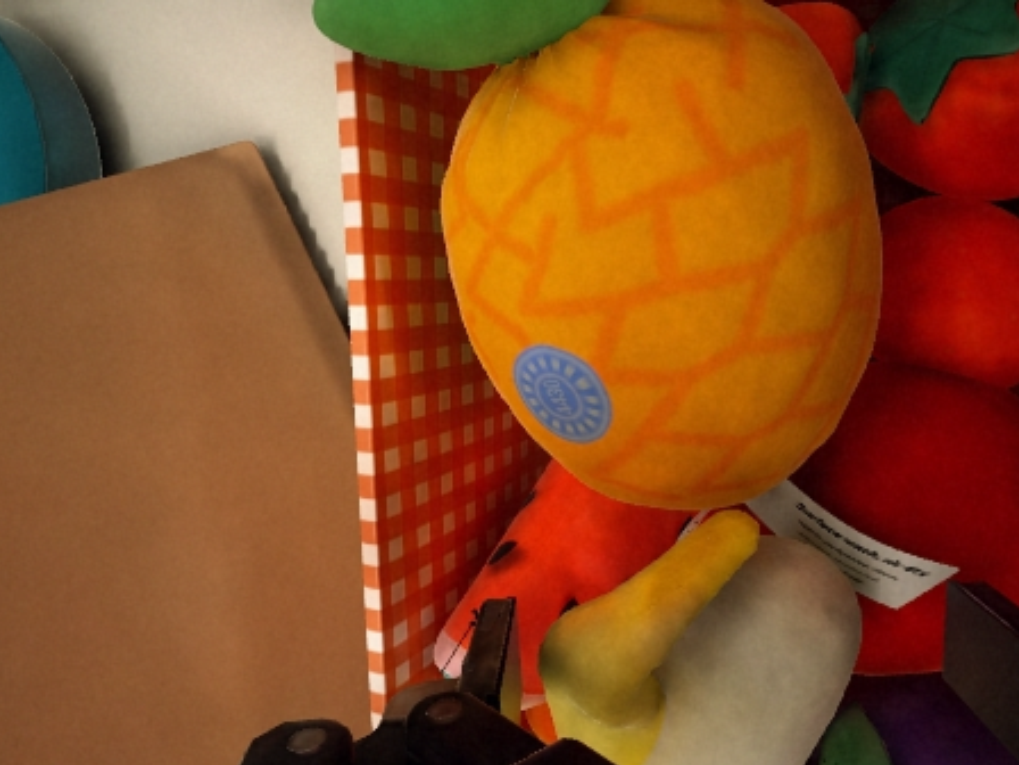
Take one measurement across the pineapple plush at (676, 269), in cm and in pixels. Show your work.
Real span ≈ 7.5 cm
Edge pixels: (482, 365), (871, 174)
Span in the image = √((871 - 482)² + (365 - 174)²) = 433 px
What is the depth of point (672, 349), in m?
0.12
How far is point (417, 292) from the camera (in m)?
0.17
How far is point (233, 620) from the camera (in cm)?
24.4
